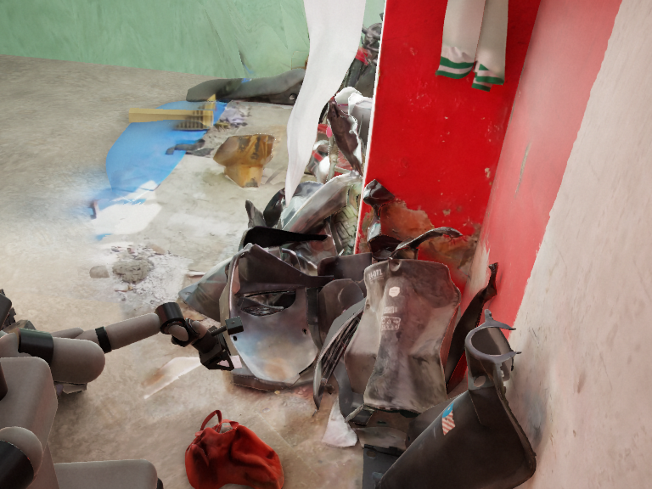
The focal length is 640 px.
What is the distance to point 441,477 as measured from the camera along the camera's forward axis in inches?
57.29

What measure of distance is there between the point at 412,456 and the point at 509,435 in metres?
0.277

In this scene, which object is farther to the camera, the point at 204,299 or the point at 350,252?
the point at 350,252

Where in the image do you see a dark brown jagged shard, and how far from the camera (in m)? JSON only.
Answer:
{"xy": [340, 132], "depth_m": 2.302}

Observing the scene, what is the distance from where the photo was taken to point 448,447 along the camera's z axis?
1.434 m

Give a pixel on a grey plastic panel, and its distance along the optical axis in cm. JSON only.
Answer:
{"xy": [384, 353], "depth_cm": 174.4}

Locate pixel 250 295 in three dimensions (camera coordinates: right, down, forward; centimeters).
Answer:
(-25.0, 16.8, 213.6)

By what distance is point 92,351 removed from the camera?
1.219 m

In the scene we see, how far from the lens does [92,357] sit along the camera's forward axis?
3.983 ft

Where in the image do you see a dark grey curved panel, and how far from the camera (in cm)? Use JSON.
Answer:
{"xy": [439, 436], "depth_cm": 146.3}

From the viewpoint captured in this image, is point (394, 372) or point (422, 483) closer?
point (422, 483)

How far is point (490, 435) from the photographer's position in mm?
1372

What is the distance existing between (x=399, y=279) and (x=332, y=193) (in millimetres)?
595

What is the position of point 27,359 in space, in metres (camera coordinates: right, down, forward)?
(-0.504, 0.194, 1.086)

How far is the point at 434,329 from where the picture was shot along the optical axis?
5.710ft

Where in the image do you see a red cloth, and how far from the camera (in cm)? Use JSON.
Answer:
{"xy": [238, 456], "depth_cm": 162.4}

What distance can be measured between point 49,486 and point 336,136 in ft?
4.930

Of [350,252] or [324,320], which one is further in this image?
[350,252]

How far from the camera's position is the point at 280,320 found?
6.848 ft

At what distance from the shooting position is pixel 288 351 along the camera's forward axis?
2.021 m

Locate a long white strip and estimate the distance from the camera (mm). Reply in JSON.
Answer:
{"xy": [330, 62], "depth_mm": 1878}

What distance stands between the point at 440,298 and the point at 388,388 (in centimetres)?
29.4
